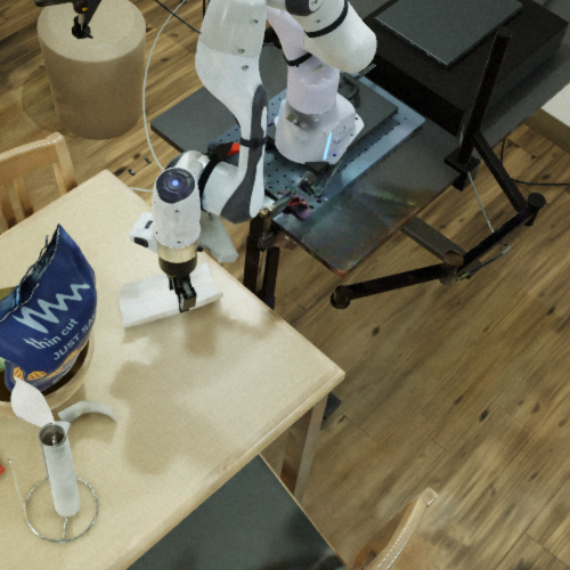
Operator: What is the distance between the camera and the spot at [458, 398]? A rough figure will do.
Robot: 3.1 m.
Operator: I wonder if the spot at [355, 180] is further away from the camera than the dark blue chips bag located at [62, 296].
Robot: Yep.
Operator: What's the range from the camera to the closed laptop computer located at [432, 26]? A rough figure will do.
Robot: 2.6 m.
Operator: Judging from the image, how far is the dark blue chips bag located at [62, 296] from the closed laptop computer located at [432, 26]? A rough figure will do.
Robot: 1.3 m.
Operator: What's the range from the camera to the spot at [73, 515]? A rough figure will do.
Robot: 1.9 m.
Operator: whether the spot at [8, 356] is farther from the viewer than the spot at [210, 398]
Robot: Nope.
